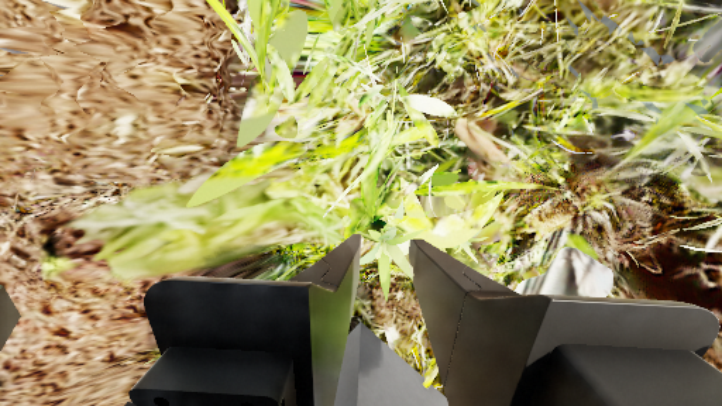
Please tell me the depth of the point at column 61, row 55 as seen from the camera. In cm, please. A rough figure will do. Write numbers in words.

Twelve centimetres.

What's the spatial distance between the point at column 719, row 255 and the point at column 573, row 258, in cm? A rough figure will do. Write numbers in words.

Seven centimetres.

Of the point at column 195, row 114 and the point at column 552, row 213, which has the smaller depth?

The point at column 195, row 114.

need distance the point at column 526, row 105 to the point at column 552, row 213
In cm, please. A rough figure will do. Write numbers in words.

Ten centimetres.

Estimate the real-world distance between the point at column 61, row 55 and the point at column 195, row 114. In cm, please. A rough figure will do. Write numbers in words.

Six centimetres.

